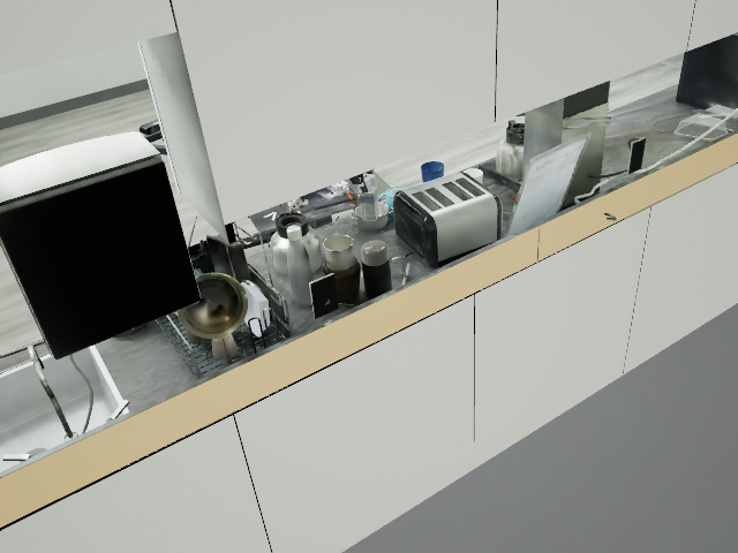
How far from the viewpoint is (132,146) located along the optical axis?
1.483 m

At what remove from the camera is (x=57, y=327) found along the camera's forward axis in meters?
1.462

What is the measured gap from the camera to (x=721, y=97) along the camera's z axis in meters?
2.943

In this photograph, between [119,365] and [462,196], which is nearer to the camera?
[119,365]

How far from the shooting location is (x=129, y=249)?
4.830 feet

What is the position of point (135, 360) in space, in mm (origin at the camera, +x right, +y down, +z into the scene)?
(-665, 238, 1996)

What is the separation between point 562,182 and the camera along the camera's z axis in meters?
2.294

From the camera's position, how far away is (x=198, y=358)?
1947mm

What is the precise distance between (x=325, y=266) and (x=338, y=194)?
902 millimetres

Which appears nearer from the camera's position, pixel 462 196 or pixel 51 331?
pixel 51 331

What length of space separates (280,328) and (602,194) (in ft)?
3.800

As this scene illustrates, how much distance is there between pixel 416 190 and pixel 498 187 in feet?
1.610

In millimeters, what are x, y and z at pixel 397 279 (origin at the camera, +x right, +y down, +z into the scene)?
(89, 9, 2210)

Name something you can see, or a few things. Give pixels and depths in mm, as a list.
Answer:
- silver bottle [299,267]: 2049 mm
- whiteboard [537,201]: 2272 mm
- round pan [221,301]: 1864 mm
- black grinder [378,282]: 2083 mm

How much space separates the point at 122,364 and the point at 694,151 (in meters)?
2.067

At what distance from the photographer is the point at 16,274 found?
1.369m

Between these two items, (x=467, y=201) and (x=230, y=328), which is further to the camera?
(x=467, y=201)

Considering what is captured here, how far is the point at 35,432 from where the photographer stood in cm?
201.8
